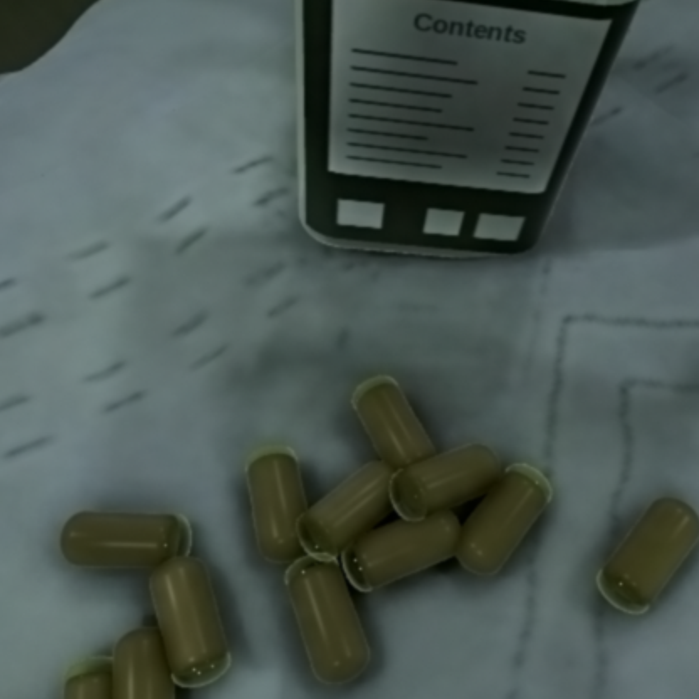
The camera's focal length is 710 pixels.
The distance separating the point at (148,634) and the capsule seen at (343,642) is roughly 0.042 m.
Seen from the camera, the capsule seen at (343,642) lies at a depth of 0.145 m.
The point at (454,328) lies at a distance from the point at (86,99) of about 0.130 m.
